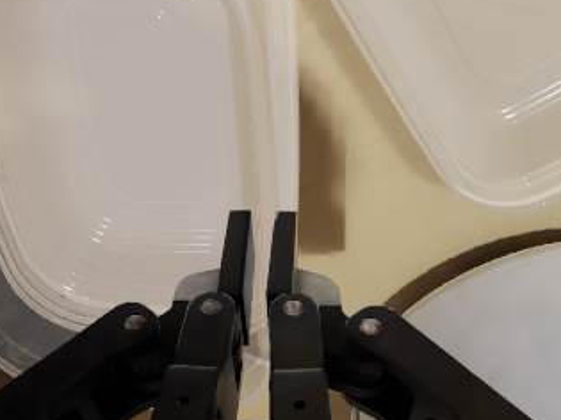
Prompt: Camera distance of the point at (168, 372)?
1) 29.3 centimetres
2) 6.4 centimetres
3) 17.6 centimetres
4) 10.6 centimetres
Response: 4) 10.6 centimetres

Prompt: Camera-wise, the point at (426, 342) or the point at (538, 371), which is closer?
1) the point at (426, 342)
2) the point at (538, 371)
Response: 1) the point at (426, 342)

Prompt: How far away does the point at (294, 356) sit from the point where this was shot?
1) 11.4 centimetres
2) 22.8 centimetres
Response: 1) 11.4 centimetres

Prompt: Under 6.1 centimetres from the camera, the point at (203, 305)?
1) Yes
2) No
Response: 2) No

